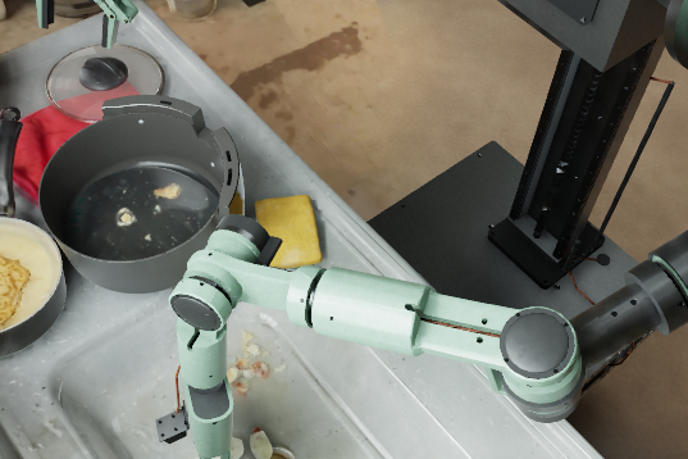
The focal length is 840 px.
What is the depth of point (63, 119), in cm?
123.0
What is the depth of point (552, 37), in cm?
100.6
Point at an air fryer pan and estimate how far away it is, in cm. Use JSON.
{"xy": [147, 128], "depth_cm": 114.0}
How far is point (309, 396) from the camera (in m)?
1.129
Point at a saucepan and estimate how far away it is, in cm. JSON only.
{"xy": [0, 221], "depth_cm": 104.9}
